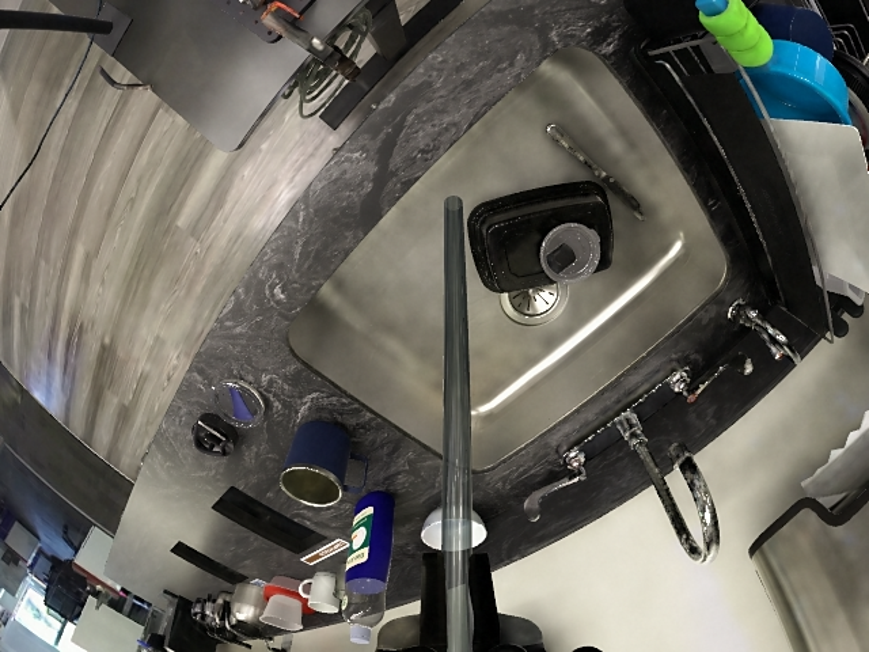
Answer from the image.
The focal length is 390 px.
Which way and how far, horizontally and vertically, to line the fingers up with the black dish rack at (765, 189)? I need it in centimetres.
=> right by 32; up by 18
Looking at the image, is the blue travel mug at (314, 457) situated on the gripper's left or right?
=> left
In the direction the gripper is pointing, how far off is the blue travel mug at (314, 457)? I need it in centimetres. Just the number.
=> 33
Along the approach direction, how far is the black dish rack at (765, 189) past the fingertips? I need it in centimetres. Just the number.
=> 20
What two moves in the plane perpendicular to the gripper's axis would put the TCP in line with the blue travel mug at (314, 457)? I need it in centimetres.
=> left by 17; down by 17
